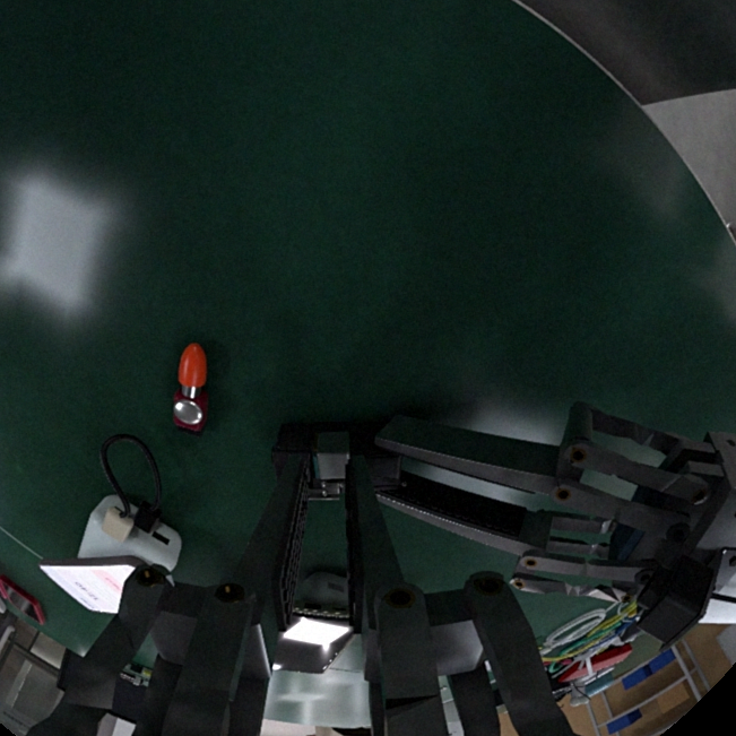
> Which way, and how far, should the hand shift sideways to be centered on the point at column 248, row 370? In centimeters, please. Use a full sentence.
The left/right displacement of the point at column 248, row 370 relative to the tool tip is 3.9 cm left.
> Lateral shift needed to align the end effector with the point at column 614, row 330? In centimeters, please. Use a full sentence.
Centering the tool tip on the point at column 614, row 330 calls for a sideways translation of 16.3 cm right.
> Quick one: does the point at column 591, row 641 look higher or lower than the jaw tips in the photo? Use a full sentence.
In the photo, the point at column 591, row 641 appears lower than the jaw tips.
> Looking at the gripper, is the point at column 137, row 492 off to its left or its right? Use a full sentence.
To grasp the point at column 137, row 492, the jaws have to slide left.
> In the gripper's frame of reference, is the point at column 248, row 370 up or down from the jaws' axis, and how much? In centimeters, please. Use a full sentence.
The up/down move of the end effector in its own frame that lines it up with the point at column 248, row 370 is 4.0 cm up.
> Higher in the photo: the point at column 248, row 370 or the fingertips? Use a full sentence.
The point at column 248, row 370 is higher in the photo.
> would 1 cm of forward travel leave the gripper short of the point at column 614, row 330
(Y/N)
Y.
